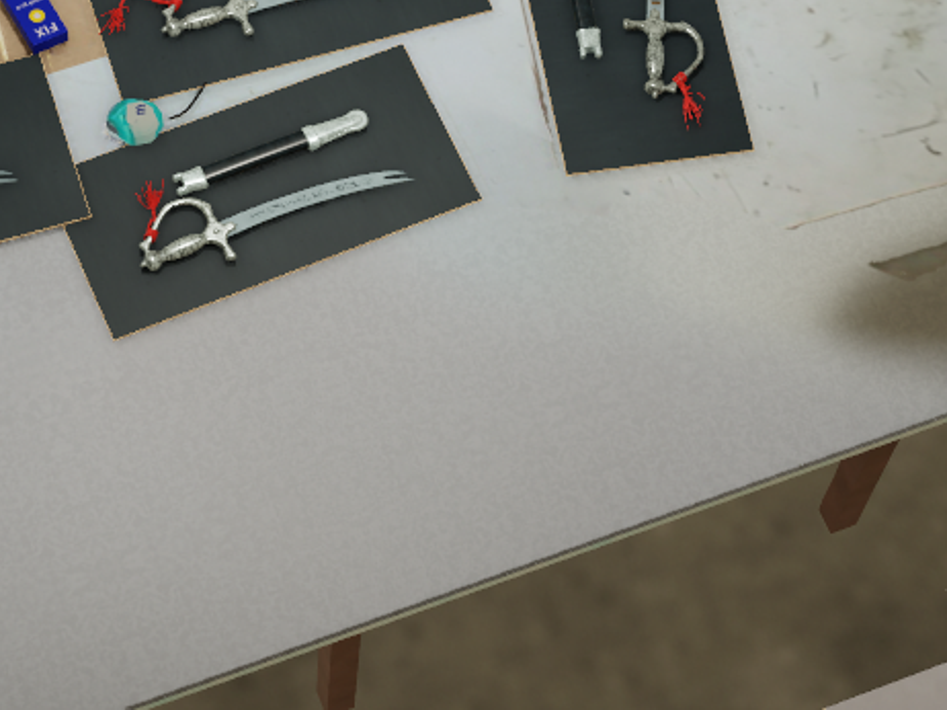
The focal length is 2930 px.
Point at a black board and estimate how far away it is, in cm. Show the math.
Pixel: (304, 165)
Endpoints: (78, 259), (442, 119)
Apparent span = √((442 − 78)² + (259 − 119)²) = 390 px
Real span ≈ 52.1 cm
Depth = focal length × real span ÷ apparent span = 2930 × 52.1 ÷ 390 = 391.4 cm
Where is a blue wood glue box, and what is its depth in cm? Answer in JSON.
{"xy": [33, 15], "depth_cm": 393.2}
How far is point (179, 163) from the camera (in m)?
3.87
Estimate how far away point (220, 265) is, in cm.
380.4
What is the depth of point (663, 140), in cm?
391.6
